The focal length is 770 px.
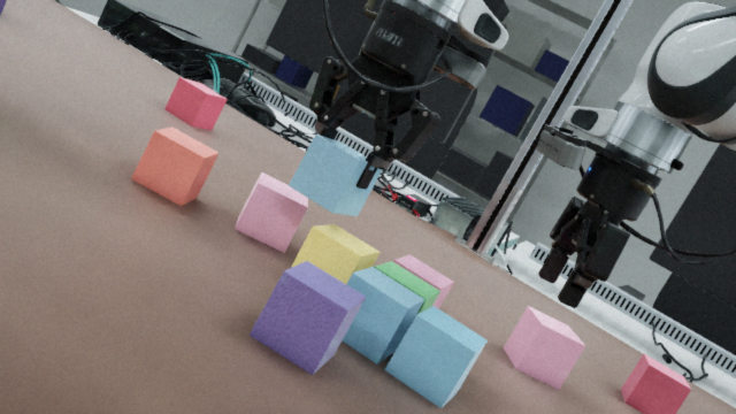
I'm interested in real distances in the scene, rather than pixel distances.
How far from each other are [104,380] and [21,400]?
0.06m

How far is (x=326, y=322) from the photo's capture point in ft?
1.96

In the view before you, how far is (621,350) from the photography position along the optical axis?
132.1 centimetres

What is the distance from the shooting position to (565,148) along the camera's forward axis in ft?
2.65

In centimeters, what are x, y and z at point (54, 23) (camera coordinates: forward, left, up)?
(150.6, 61.0, 35.7)

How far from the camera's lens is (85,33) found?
157.8 centimetres

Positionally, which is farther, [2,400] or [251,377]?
[251,377]

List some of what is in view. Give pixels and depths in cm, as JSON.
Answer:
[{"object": "salmon-red block", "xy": [185, 161], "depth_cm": 82.6}, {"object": "cables", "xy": [183, 68], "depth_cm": 173.7}, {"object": "light blue block", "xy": [424, 350], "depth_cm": 67.6}, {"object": "pink block", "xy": [533, 347], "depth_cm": 89.2}, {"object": "red block", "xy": [654, 393], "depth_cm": 99.4}, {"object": "purple block", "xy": [293, 308], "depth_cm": 60.2}]

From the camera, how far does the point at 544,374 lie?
901 mm

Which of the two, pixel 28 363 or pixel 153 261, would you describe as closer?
pixel 28 363

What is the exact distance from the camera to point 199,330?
1.895 feet

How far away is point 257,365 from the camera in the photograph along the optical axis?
1.878 feet

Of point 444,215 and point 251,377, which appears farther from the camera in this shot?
point 444,215

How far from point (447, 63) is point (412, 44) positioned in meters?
0.07

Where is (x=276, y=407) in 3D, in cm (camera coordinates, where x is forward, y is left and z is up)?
(52.7, 6.2, -13.7)

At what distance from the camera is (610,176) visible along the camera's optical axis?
0.84 m

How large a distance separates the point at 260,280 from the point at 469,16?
0.33 meters

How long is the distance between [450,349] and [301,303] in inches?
5.83
